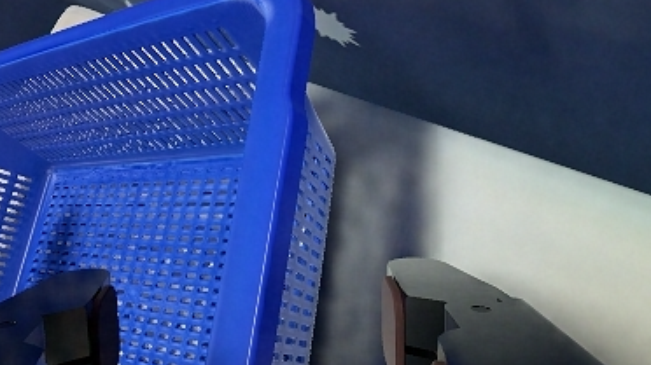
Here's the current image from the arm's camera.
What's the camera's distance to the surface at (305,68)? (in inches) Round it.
Roughly 7in.
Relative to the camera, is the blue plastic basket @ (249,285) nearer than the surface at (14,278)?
yep
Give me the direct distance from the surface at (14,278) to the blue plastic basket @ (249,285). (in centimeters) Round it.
~32cm
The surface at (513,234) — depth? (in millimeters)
238mm or so.
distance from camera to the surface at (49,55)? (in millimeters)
I'd estimate 277mm.
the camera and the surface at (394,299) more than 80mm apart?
yep
